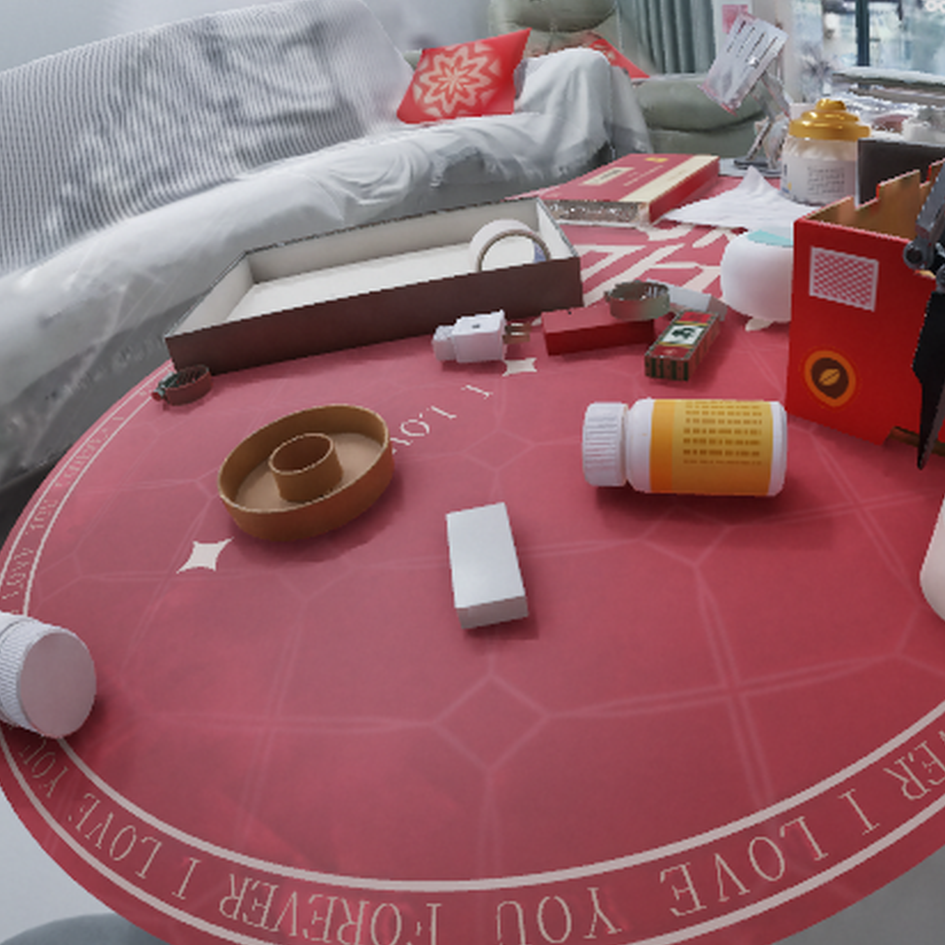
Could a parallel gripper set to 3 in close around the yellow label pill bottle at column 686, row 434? yes
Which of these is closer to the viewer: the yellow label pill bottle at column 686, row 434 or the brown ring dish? The yellow label pill bottle is nearer.
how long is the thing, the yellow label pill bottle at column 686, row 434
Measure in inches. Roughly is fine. Probably 3 in.
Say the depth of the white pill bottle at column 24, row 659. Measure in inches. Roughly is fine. It's about 6 in away.
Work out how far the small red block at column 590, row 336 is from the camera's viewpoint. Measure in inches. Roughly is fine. About 14 in.
